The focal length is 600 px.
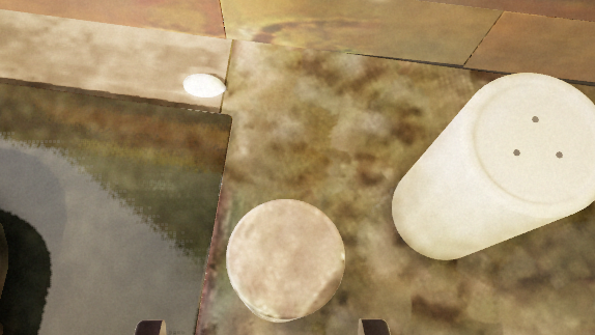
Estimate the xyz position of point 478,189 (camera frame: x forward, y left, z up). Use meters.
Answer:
(0.148, -0.044, -0.005)

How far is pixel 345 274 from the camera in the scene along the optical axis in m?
0.227

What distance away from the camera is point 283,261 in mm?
149

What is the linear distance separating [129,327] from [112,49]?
113 millimetres

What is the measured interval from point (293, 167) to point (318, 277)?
9.3cm

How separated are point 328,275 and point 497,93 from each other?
63mm

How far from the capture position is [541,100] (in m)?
0.154

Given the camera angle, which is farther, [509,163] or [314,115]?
[314,115]

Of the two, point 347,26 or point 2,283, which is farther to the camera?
point 347,26

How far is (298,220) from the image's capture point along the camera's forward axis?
0.497 ft

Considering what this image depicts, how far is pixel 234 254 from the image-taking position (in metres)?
0.148

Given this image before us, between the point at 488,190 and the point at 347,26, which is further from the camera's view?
the point at 347,26

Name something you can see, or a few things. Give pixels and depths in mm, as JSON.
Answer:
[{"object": "small cylinder", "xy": [281, 276], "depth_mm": 148}, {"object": "white shaker", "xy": [528, 178], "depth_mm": 148}, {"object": "seed", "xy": [206, 86], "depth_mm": 240}]

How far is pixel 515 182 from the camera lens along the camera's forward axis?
14.8 cm

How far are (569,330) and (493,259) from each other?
0.036m

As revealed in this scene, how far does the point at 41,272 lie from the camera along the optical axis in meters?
0.217

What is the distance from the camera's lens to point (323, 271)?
0.149 m

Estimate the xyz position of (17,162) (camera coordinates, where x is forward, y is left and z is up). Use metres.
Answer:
(0.226, 0.108, 0.002)
